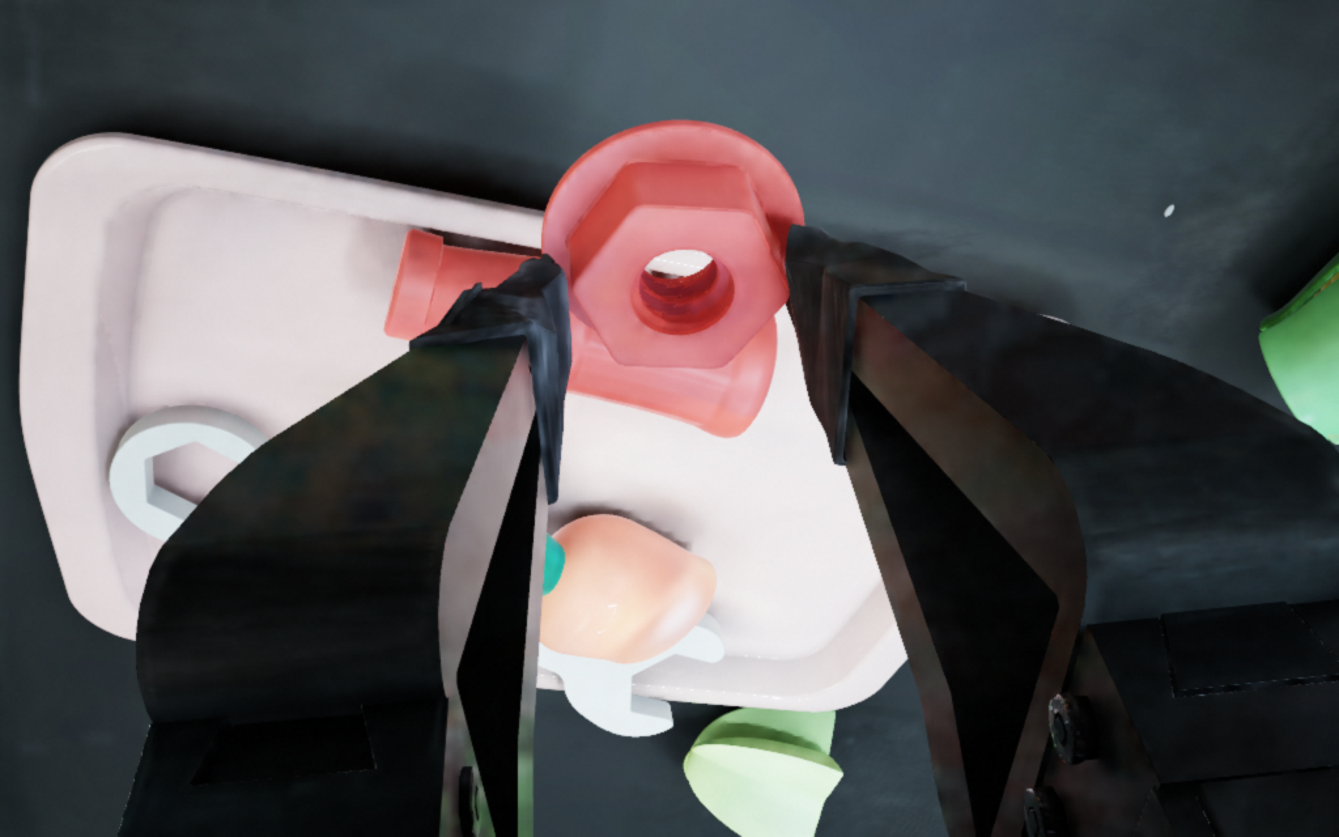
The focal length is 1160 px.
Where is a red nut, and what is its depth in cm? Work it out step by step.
Position in the image: (700, 207)
Endpoints: (588, 326), (765, 149)
Span in the image = √((765 − 588)² + (326 − 149)²) = 250 px
Real span ≈ 3.1 cm
Depth = focal length × real span / span in the image = 1160 × 3.1 / 250 = 14.4 cm
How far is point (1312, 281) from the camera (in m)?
0.25
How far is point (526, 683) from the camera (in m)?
0.11
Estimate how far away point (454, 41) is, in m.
0.21
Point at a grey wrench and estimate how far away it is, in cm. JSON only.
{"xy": [209, 423], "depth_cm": 25.1}
